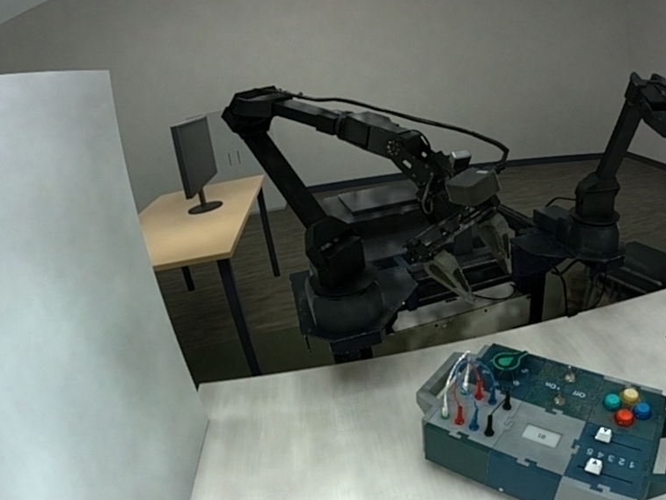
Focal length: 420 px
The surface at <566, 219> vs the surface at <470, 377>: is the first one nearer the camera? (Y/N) N
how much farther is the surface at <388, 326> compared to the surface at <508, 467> 524 mm
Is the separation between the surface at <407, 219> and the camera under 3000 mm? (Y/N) Y
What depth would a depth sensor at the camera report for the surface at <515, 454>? 448 mm
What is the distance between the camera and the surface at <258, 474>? 591 mm
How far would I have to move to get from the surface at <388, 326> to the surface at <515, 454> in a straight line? 536 mm
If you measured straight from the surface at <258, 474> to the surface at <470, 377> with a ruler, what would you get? 367 mm
